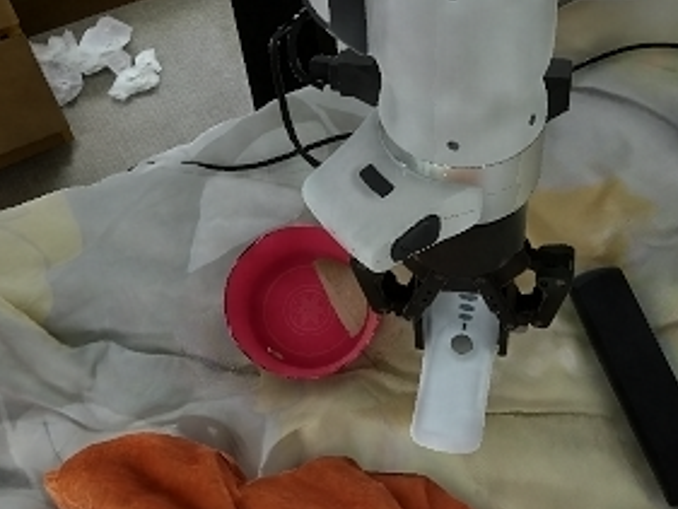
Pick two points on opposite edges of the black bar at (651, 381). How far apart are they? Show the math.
Physical size ≈ 4.9 cm
Opposite edges: (617, 399), (672, 371)
Apparent size = √((672 - 617)² + (399 - 371)²) = 62 px
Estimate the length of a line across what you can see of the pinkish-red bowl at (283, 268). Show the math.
Physical size ≈ 11.6 cm
Opposite edges: (264, 236), (327, 373)
Apparent size = √((327 - 264)² + (373 - 236)²) = 151 px
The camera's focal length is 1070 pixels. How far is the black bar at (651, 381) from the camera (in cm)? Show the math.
Depth = focal length · physical size / apparent size = 1070 · 4.9 / 62 = 84.6 cm
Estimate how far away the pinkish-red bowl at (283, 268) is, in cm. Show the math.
Depth = focal length · physical size / apparent size = 1070 · 11.6 / 151 = 82.2 cm
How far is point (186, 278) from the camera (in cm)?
87.0
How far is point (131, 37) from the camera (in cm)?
202.8
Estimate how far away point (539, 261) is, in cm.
66.0
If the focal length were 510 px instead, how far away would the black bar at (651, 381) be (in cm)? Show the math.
Depth = focal length · physical size / apparent size = 510 · 4.9 / 62 = 40.3 cm
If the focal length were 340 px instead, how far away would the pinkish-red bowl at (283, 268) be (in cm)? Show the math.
Depth = focal length · physical size / apparent size = 340 · 11.6 / 151 = 26.1 cm
